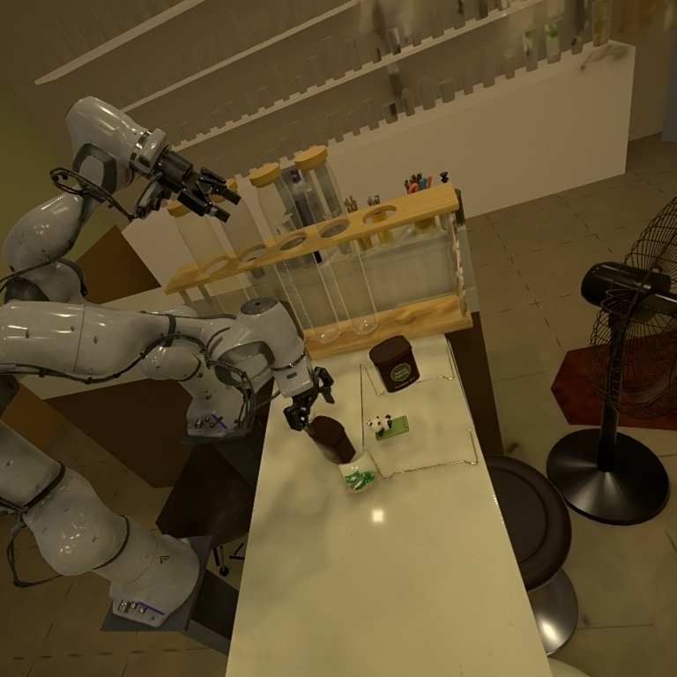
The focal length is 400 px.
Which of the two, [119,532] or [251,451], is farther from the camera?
[251,451]

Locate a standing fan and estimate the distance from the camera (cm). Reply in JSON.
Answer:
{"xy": [611, 492], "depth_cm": 168.6}

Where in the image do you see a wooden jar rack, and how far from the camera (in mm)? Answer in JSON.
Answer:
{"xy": [413, 206], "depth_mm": 1091}

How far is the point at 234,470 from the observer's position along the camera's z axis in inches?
78.28

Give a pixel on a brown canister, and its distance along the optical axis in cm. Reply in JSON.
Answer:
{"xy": [340, 451], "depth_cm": 100.8}

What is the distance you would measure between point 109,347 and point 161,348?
0.434 m

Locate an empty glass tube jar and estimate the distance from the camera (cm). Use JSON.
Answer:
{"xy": [351, 280], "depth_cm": 122.4}

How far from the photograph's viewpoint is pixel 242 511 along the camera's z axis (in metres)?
1.805

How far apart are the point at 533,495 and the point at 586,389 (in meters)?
1.202

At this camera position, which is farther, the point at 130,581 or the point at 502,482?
the point at 502,482

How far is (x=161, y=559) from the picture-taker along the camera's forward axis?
2.887ft

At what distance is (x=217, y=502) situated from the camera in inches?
75.87

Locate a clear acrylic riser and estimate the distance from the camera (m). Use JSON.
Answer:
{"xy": [430, 396], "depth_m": 0.947}

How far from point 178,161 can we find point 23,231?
403 mm

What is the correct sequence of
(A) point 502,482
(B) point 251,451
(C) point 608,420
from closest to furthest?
(A) point 502,482 → (B) point 251,451 → (C) point 608,420

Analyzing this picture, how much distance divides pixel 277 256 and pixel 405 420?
590 millimetres

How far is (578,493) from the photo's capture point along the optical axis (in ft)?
5.696

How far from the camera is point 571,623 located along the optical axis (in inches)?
57.12

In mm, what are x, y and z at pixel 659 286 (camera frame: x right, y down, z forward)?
(858, -138, 1080)

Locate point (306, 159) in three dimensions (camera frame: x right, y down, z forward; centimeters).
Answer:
(-8.1, -44.8, 101.7)

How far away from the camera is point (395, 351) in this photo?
3.073ft

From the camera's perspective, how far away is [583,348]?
90.75 inches
